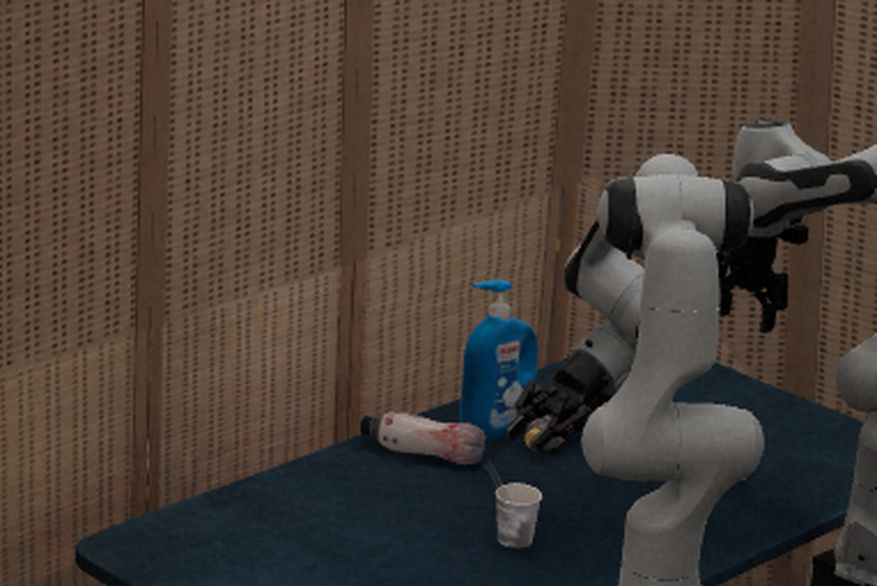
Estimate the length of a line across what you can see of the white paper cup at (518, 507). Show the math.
True size ≈ 10.0 cm
Endpoints: (518, 485), (518, 546)
Size in pixels = 546 - 485 = 61 px
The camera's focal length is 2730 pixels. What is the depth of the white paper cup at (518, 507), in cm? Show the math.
Depth = focal length × true size / size in pixels = 2730 × 10.0 / 61 = 447.5 cm
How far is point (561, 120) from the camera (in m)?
5.23
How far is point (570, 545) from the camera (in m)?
4.33
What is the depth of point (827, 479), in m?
4.59
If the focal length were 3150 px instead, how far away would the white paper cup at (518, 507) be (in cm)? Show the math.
Depth = focal length × true size / size in pixels = 3150 × 10.0 / 61 = 516.4 cm
